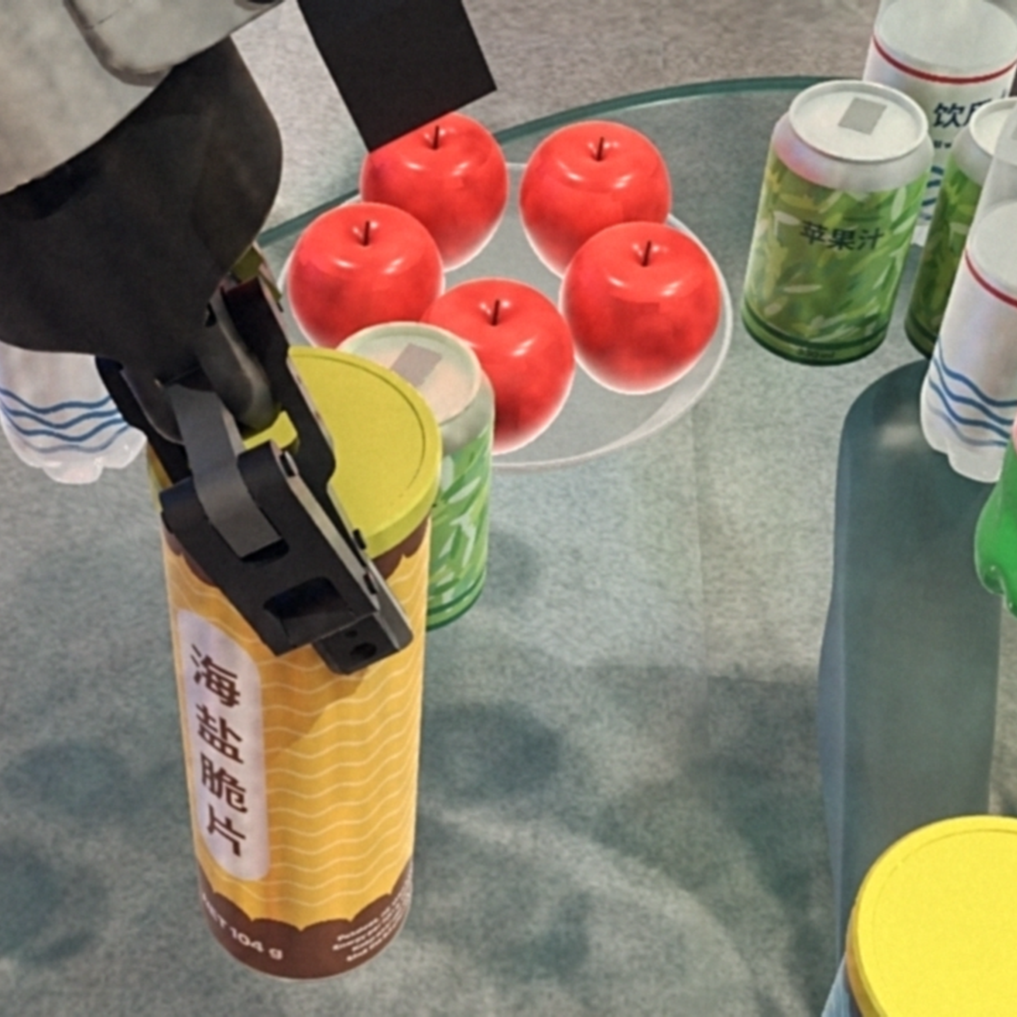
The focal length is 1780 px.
Input: For a two-finger grasp, how wide is the green can seen at (x=856, y=158)? I need it in centimetres.
Output: 6.5 cm
Input: What's the overall length of the green can seen at (x=856, y=158)? I need it in centimetres.
Output: 12.4 cm
Input: I want to know how far the green can seen at (x=856, y=158) is from the camera. I need it in centimetres.
Output: 71.5 cm
